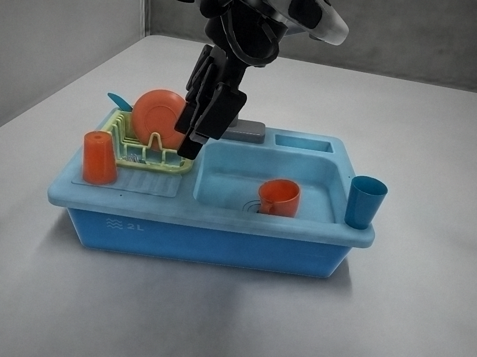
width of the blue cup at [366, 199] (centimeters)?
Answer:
3.6 cm.
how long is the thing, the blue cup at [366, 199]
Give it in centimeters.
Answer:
6.3 cm.
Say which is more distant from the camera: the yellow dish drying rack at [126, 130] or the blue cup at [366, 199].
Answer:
The yellow dish drying rack.
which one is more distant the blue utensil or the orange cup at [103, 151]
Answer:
The blue utensil.
